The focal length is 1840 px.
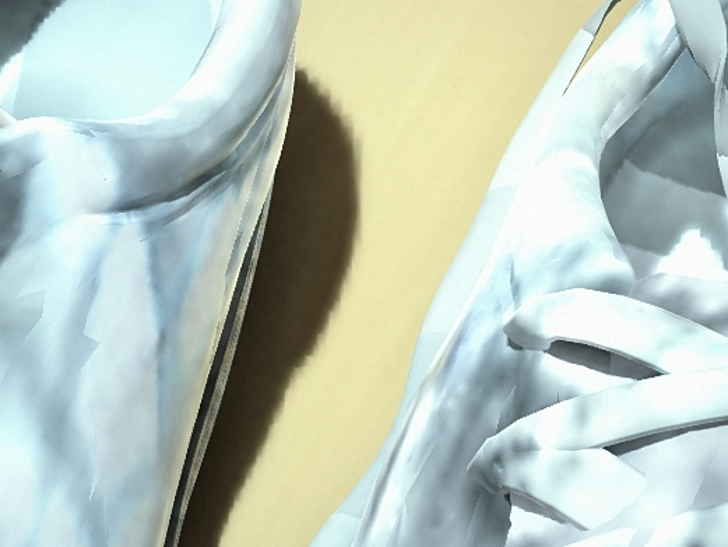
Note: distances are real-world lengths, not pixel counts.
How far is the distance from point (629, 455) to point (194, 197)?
0.100 metres

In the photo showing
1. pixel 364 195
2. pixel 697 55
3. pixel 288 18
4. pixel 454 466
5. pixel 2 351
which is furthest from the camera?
pixel 364 195

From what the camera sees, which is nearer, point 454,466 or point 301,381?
point 454,466

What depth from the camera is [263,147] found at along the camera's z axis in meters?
0.321

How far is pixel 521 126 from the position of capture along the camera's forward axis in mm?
328

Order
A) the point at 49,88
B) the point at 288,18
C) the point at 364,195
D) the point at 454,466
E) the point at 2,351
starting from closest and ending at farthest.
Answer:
the point at 454,466 < the point at 2,351 < the point at 288,18 < the point at 49,88 < the point at 364,195

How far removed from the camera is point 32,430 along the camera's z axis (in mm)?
274

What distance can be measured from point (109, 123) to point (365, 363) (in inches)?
3.77

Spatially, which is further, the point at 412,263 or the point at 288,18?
the point at 412,263

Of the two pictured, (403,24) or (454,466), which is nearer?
(454,466)

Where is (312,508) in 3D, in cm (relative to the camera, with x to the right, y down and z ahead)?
(-1.0, 4.4, 34.4)

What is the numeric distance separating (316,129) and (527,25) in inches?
2.11

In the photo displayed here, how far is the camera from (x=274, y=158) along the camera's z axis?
330 mm

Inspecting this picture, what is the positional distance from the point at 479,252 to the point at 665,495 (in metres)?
0.089

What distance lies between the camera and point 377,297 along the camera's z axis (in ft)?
1.208

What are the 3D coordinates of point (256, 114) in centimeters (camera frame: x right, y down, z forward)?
(-1.8, -2.7, 31.0)

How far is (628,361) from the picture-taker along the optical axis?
0.774 feet

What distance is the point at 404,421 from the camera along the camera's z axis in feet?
0.894

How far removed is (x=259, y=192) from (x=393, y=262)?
5.4 cm

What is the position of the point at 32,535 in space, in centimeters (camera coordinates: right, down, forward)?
(-4.9, 3.9, 27.2)

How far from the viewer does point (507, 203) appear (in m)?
0.315

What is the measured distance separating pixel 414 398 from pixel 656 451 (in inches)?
2.15

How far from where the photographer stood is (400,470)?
26.2 centimetres
